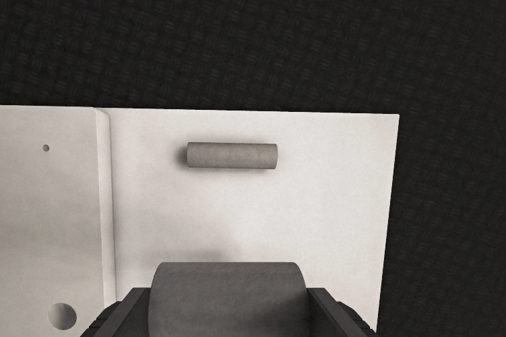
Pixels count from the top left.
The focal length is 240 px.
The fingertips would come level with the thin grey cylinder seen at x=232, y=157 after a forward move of 4.3 cm.
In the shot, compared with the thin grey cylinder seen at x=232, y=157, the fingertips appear lower.
